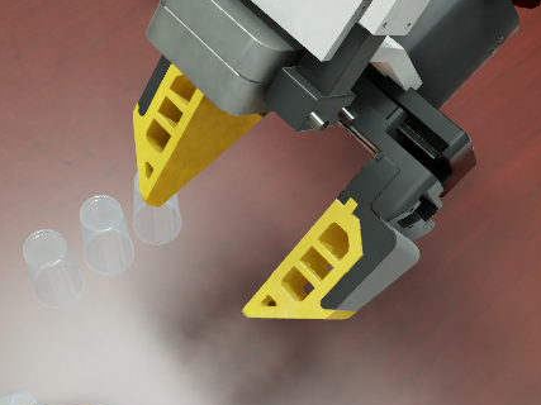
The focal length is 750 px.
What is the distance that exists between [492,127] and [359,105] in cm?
31.6

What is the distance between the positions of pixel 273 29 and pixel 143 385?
0.278 metres

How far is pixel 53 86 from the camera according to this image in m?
0.515

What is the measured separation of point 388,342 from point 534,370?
0.288 ft

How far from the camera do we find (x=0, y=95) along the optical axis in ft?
1.665

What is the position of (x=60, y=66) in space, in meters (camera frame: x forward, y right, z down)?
(0.524, -0.150, -0.097)

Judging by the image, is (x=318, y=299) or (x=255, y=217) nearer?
(x=318, y=299)

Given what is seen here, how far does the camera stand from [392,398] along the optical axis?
1.437 ft

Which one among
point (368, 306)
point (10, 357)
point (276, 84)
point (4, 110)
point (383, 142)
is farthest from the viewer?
point (4, 110)

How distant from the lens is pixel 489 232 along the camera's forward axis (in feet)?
1.631

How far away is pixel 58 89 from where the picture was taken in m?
0.515

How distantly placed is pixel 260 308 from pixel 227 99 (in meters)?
0.099

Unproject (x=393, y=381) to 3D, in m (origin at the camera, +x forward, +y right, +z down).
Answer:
(0.443, 0.072, 0.105)

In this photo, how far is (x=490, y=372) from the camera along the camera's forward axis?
452 millimetres

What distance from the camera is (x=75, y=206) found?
18.65 inches

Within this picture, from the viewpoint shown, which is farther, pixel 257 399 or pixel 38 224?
pixel 38 224

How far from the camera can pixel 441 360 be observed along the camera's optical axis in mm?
452
